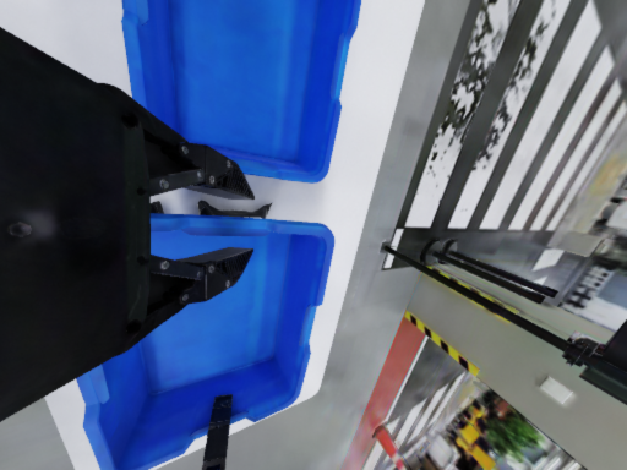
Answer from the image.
Pixel 414,207 appears at a camera distance of 175 centimetres.
Depth comparison of pixel 279,395 and pixel 211,82: the farther is pixel 279,395.
Seen from the camera, pixel 126,3 lies at a depth of 17 centimetres.
Seen from the camera, pixel 216,12 lies at a depth of 24 centimetres.
